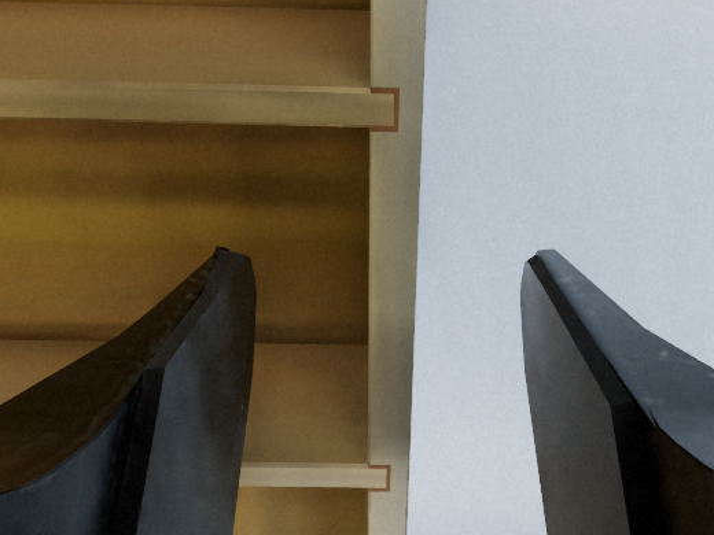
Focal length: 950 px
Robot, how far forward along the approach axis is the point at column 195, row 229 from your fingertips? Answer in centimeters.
2.0
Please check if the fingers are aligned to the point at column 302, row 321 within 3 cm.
No.
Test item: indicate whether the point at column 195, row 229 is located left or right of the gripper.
left
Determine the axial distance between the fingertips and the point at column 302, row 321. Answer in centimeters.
1.2
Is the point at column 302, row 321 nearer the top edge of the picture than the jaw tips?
No.
